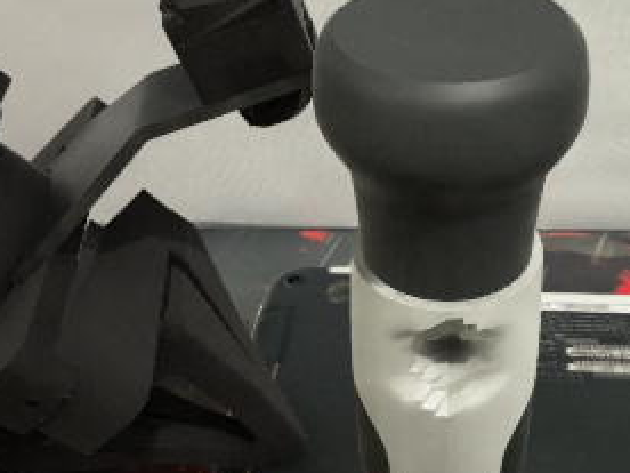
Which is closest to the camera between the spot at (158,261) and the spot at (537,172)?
the spot at (537,172)
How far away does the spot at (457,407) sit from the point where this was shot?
0.070 m
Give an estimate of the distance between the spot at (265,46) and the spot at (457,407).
0.118 m
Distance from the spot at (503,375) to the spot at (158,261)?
0.155 m
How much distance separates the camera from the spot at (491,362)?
0.068 m
